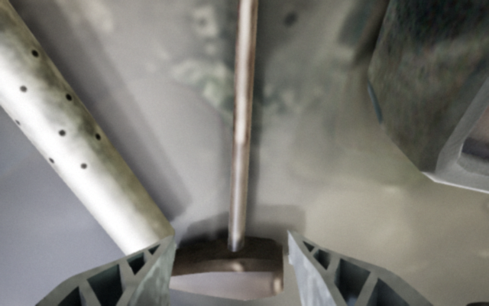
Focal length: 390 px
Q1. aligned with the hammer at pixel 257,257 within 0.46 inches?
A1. no

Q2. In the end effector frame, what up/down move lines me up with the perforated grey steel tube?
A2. Jog 1.1 inches up.

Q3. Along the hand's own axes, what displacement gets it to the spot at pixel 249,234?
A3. It's 0.3 inches right, 0.9 inches down and 2.4 inches forward.

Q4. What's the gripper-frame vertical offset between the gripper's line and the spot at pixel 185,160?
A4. Offset is 0.7 inches up.

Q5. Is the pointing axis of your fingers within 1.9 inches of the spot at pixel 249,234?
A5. yes

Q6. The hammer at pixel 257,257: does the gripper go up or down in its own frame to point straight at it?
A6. Move the gripper down.

